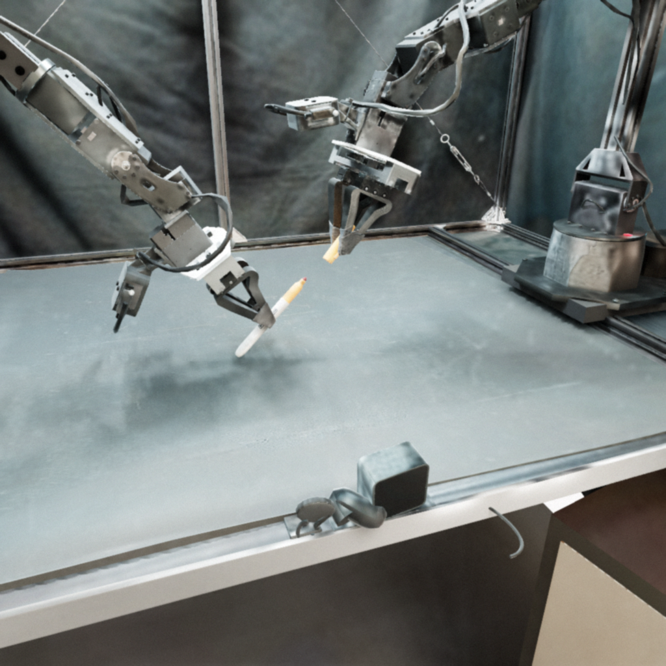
- Distance between the surface at (53, 480) and the surface at (657, 67) please
In inches, please. Answer in JSON.
- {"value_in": 40.1}
- Distance between the surface at (603, 377) and the surface at (86, 545) please
In inches, please. Answer in JSON.
- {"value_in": 21.7}
- Distance between the surface at (243, 32) and the surface at (186, 239) please
In inches, please. Answer in JSON.
- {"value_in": 21.9}
- How much distance separates the camera from the surface at (657, 67)? In inches, please. Answer in JSON.
- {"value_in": 35.4}
